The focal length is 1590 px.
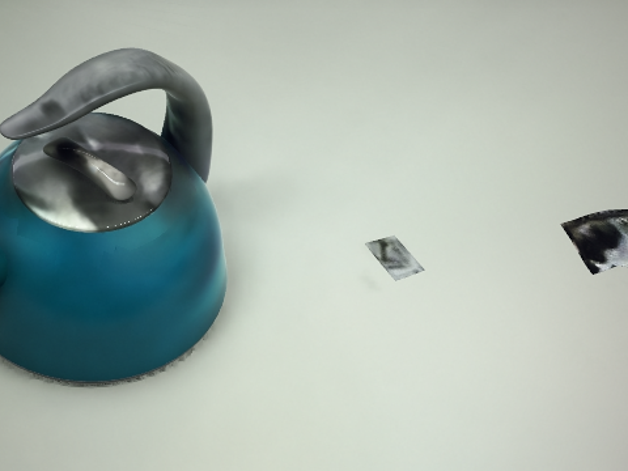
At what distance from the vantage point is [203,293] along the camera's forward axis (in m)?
0.71

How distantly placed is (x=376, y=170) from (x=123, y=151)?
0.532 feet

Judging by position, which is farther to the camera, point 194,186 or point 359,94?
point 359,94

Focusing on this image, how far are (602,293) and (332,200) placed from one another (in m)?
0.14

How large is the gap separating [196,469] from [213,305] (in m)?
0.08

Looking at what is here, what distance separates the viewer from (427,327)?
742 mm

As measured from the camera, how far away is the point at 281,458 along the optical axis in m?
0.69

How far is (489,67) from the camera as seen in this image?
2.852ft

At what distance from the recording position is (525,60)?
876mm

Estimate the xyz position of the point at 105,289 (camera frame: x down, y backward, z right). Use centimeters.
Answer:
(2.3, -67.1, -8.8)

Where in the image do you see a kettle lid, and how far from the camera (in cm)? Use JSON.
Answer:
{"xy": [87, 172], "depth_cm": 67.5}

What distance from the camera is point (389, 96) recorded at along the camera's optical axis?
0.85 metres

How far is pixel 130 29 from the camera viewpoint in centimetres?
86.0

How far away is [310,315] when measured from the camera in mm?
740

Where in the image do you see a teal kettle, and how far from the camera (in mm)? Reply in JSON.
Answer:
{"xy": [69, 308], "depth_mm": 673}

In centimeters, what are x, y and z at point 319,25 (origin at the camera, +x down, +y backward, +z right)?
(-11.6, -87.8, 0.3)

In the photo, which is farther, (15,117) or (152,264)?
(152,264)

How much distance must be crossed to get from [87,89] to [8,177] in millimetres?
67

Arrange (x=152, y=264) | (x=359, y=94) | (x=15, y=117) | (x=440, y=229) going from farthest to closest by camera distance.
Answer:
(x=359, y=94)
(x=440, y=229)
(x=152, y=264)
(x=15, y=117)
